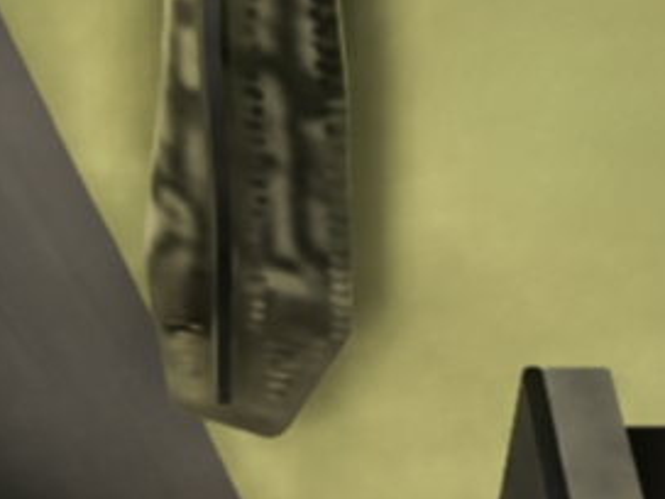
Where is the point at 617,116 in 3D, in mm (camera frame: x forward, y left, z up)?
(175, -32, 15)

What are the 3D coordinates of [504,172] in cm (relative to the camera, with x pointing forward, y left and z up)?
(18.2, -2.0, 0.9)

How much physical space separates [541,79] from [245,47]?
3.5 cm

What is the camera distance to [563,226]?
18.9cm

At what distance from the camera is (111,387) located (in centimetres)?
21.7

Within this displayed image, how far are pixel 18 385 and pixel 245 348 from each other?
0.041 m

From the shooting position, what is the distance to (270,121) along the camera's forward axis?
6.43 inches

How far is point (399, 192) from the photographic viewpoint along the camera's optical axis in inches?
7.26

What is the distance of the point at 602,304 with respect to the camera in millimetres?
201

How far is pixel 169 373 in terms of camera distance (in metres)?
0.198

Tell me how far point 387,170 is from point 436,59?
1.8 cm

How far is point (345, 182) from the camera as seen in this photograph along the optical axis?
17.2cm

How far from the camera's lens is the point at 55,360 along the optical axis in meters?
0.212

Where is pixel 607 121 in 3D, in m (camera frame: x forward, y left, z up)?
(0.176, -0.031, 0.014)

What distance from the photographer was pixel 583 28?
6.51 inches
